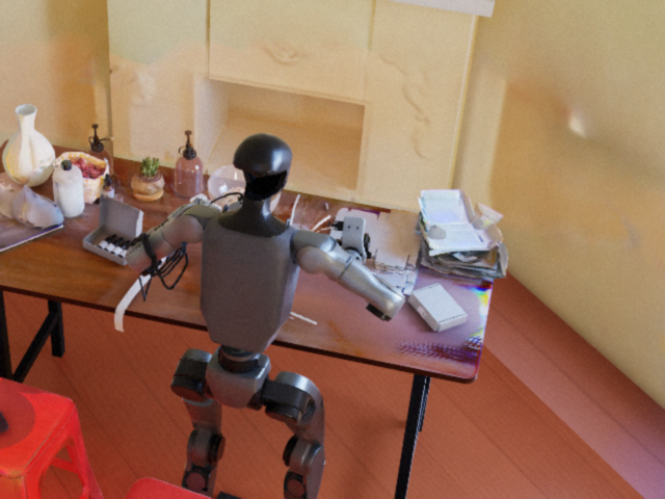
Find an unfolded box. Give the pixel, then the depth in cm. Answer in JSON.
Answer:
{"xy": [444, 210], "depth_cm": 341.2}

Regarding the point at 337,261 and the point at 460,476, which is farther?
the point at 460,476

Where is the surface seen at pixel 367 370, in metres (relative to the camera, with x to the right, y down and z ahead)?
(0.108, 0.375, 4.043)

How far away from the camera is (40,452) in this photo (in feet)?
10.283

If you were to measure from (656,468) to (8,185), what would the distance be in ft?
6.596

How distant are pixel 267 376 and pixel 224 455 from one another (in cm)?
80.1

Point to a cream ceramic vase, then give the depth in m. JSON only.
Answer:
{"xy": [27, 168], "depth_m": 3.409}

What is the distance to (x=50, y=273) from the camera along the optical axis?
321.5 cm

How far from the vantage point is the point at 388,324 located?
3163 mm

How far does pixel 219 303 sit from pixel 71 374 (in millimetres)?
1238

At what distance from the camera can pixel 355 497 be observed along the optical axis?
12.010 ft

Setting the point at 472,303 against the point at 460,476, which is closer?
the point at 472,303

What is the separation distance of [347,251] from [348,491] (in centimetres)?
95.7

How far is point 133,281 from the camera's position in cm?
321.7

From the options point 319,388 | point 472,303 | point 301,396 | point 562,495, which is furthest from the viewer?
point 319,388

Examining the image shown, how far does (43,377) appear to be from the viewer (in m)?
3.927

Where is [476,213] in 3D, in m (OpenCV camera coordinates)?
(0.378, -0.094, 3.432)

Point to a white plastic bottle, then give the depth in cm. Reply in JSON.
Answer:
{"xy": [69, 187], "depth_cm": 332.7}

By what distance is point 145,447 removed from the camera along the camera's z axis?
3.747 meters

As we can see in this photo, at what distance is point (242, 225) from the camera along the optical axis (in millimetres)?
2788

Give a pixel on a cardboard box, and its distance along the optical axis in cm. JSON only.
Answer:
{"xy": [445, 311], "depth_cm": 317.6}
